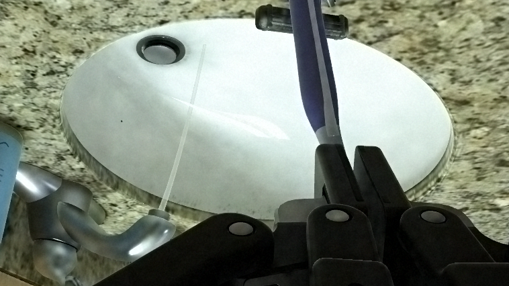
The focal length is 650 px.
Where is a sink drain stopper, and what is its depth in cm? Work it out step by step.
Pixel: (158, 49)
Edge pixels: (143, 53), (175, 53)
Apparent size = 175 - 143 = 32 px
Physical size ~ 3.7 cm
Distance = focal length * physical size / apparent size = 650 * 3.7 / 32 = 75.2 cm
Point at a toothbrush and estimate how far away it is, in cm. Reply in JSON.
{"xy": [311, 39], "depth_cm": 19.1}
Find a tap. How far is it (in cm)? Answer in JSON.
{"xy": [61, 201], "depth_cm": 66.0}
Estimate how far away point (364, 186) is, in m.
0.153
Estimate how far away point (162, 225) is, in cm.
60.8
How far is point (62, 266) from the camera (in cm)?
63.2
